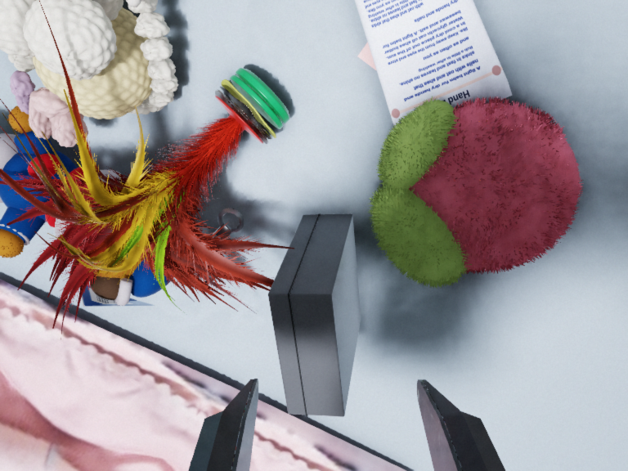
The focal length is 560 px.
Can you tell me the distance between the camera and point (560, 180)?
248mm

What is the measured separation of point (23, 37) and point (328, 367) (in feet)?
0.62

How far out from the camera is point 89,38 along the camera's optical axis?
21.2cm

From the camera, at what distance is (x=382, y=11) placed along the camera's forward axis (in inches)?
9.31

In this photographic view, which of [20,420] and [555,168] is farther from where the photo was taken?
[20,420]

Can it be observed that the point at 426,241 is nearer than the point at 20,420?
Yes

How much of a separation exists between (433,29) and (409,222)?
85 mm

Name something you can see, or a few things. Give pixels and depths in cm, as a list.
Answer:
- dark grey small box (323, 298): 23.5 cm

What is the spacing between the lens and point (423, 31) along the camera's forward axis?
0.785 feet

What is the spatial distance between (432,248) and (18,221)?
0.20 m

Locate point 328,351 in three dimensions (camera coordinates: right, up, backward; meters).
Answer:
(0.006, -0.052, -0.248)

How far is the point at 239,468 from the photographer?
5.86 inches

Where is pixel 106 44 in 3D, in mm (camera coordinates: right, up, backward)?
(-81, 75, -218)

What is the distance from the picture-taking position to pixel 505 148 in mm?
243

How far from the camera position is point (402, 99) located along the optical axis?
26.0 cm

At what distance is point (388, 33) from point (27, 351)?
290mm

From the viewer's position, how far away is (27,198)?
0.631ft

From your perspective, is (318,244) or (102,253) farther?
(318,244)
